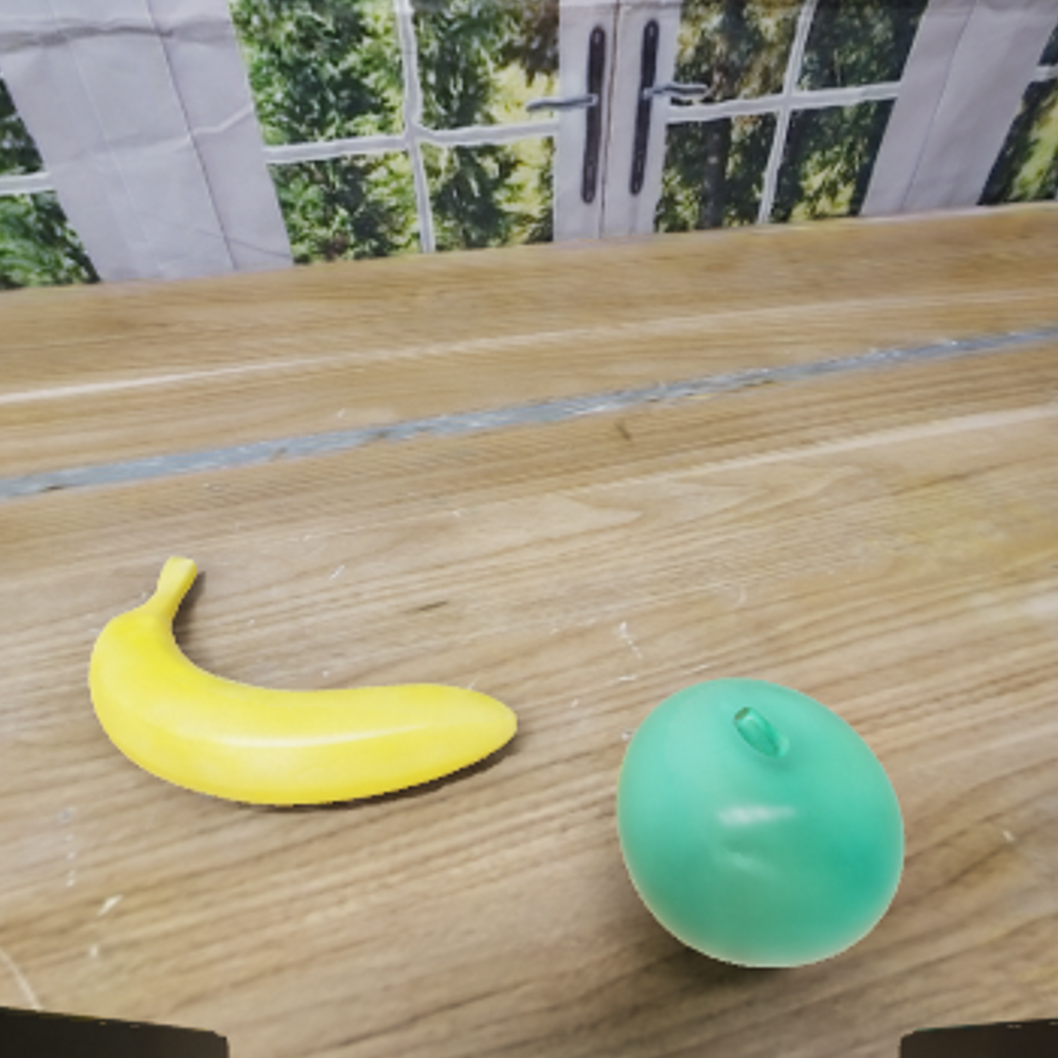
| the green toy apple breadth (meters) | 0.067 |
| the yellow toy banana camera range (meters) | 0.218 |
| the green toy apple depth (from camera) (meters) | 0.146 |
